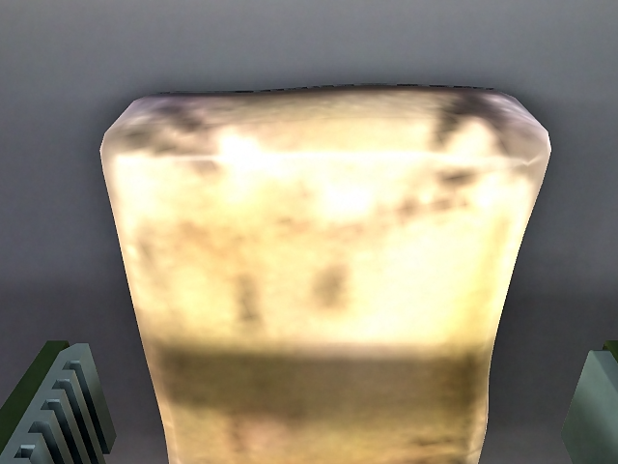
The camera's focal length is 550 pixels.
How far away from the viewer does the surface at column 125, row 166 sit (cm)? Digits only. 9.0
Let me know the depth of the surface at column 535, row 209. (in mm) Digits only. 119
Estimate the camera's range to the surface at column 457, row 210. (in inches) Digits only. 3.6
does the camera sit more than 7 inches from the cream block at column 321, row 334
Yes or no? No
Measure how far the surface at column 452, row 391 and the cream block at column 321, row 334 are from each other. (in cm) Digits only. 3.1
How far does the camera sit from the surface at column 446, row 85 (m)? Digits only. 0.105
